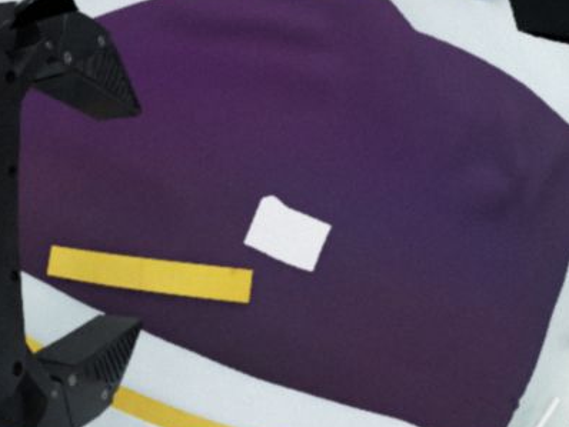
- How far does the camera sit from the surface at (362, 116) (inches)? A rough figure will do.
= 11
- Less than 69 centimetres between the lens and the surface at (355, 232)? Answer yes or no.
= yes
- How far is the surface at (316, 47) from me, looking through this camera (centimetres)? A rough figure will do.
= 28
